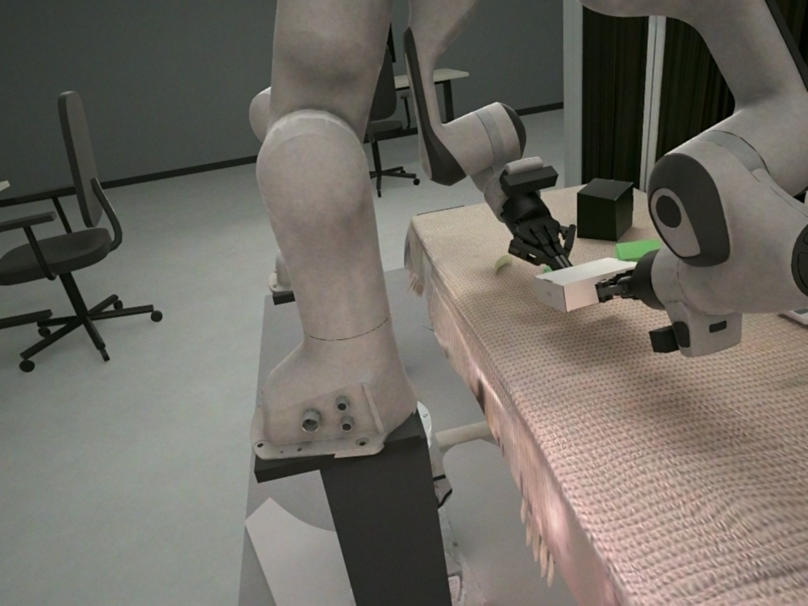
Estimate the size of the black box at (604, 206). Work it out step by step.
Physical size: about 13.8 cm
Endpoints: (602, 240), (606, 179)
Size in the image = sqrt((606 - 602)^2 + (240 - 179)^2) = 61 px
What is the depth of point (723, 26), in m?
0.503
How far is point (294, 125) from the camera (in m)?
0.507
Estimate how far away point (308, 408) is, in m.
0.669
